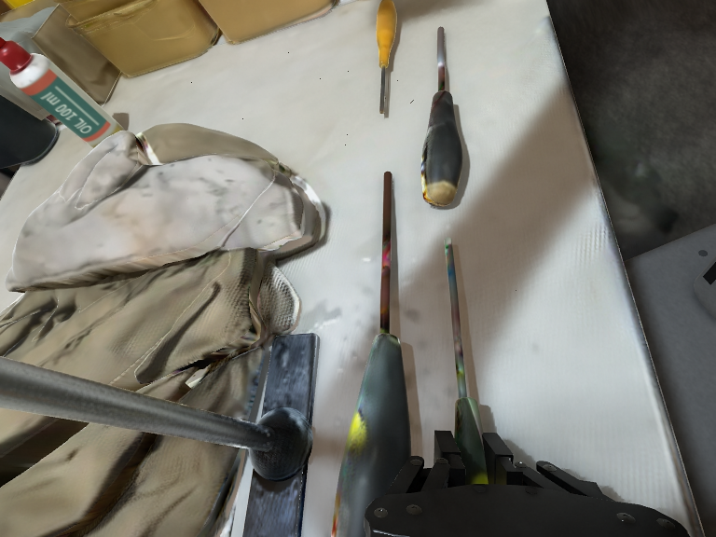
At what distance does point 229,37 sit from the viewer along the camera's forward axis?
1.504ft

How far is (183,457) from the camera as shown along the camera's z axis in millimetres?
212

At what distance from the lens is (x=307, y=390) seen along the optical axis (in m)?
0.233

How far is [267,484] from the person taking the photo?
0.706ft

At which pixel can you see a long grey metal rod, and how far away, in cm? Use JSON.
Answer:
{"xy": [78, 400], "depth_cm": 11.7}

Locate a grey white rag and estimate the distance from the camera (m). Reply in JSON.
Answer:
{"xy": [97, 238], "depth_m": 0.254}

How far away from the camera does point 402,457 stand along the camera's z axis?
185 mm

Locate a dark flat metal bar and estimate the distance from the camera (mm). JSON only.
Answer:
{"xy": [299, 354], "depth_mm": 245}

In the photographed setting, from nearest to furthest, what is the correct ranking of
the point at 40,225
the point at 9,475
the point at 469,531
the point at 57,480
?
1. the point at 469,531
2. the point at 57,480
3. the point at 9,475
4. the point at 40,225

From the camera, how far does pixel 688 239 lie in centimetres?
67.2

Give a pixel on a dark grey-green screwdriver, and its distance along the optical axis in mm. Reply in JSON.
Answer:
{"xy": [362, 475], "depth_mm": 177}

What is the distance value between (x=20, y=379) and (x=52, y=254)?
0.630ft

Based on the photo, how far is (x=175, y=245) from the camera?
0.833 ft

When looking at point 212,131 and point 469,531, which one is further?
point 212,131

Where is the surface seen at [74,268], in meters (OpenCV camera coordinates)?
(-0.183, 0.000, 0.260)

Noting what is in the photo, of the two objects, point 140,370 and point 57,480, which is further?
point 140,370

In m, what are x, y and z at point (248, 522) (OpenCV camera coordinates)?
(-0.057, 0.132, 0.209)

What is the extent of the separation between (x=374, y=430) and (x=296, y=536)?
70mm

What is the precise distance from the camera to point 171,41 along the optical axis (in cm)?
46.2

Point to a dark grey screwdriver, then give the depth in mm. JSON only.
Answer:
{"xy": [443, 136], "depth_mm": 262}

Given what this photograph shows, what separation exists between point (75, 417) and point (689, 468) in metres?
0.705

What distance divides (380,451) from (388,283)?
0.305ft

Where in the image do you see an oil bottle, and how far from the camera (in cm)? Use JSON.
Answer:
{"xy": [41, 88], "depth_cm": 37.2}
